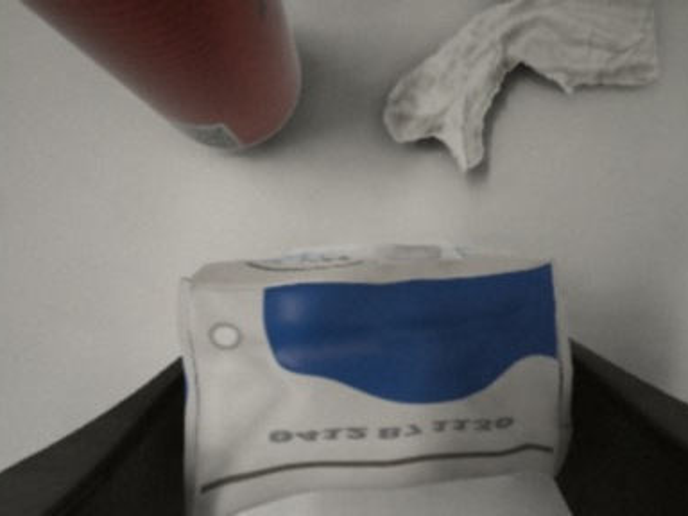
Question: How far back from the lens is the spot at <287, 249>, in metres? Round it. Answer in JSON.
Answer: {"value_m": 0.20}

Question: How far off is the spot at <386, 85> from whoever took this picture, in metres? Round it. Answer in JSON.
Answer: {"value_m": 0.20}

Question: Farther one, the crumpled white paper at pixel <450, 83> or the spot at <221, 491>? Answer in JSON.
Answer: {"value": "crumpled white paper at pixel <450, 83>"}

Question: what is the distance from camera to the spot at <147, 275> minus the distance to the spot at <210, 267>
I need it in metres. Round it. Answer in JSON.
Answer: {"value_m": 0.11}

Question: what is distance of the spot at <619, 54> to the camera
I need it in metres. Round it. Answer in JSON.
Answer: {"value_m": 0.19}

Question: Tell me if the spot at <248, 459> is nearer to the camera than 0.03 m. Answer in JSON.
Answer: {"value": false}

